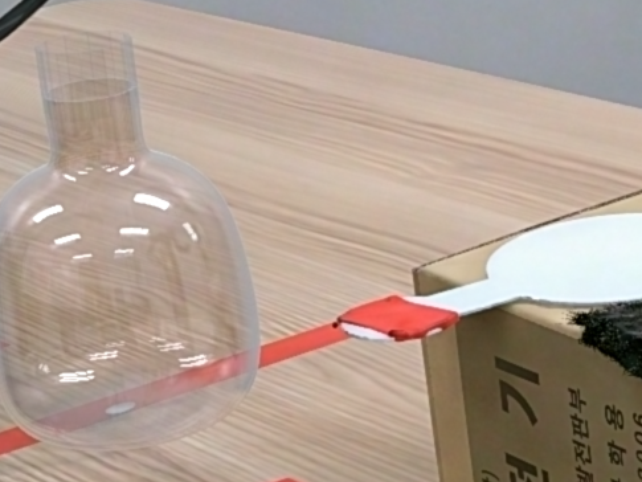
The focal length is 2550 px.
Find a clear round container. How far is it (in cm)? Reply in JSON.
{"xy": [89, 362], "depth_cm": 86.1}
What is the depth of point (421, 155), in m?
1.22
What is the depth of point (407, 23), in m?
1.67
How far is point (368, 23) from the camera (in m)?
1.67
